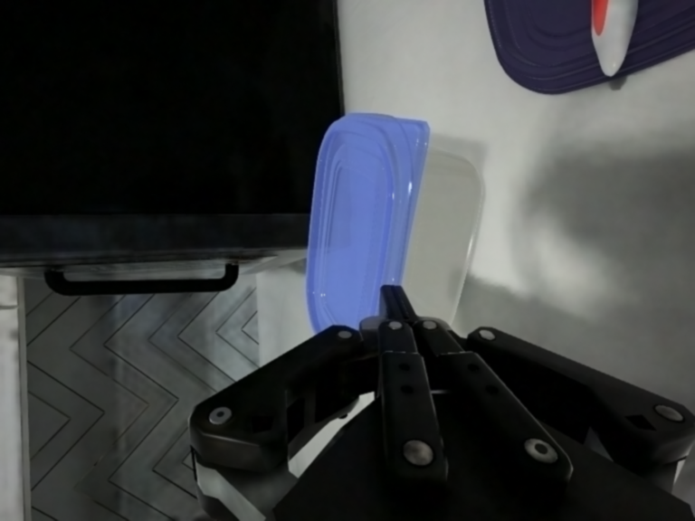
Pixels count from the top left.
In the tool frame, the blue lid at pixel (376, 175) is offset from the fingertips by 0.4cm to the left, 5.6cm up and 3.2cm forward.
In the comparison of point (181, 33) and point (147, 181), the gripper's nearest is point (147, 181).
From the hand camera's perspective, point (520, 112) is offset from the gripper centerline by 8.7cm up.
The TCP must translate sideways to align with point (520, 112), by 7.2cm to the right.
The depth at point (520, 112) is 18.5cm.
